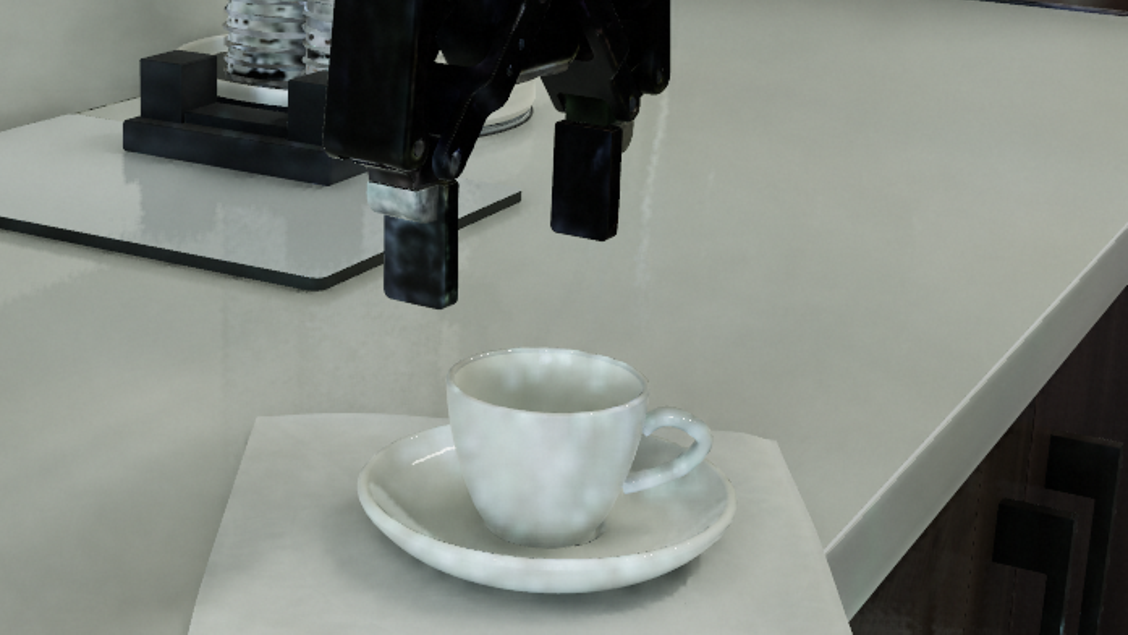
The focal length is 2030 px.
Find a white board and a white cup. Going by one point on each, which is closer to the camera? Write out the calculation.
White board: pixel (102, 180), depth ≈ 103.9 cm
White cup: pixel (517, 439), depth ≈ 60.0 cm
Comparison: 60.0 < 103.9
Closer to the camera: white cup
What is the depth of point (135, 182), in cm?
103.9
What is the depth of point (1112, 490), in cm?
104.7
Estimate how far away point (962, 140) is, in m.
1.251
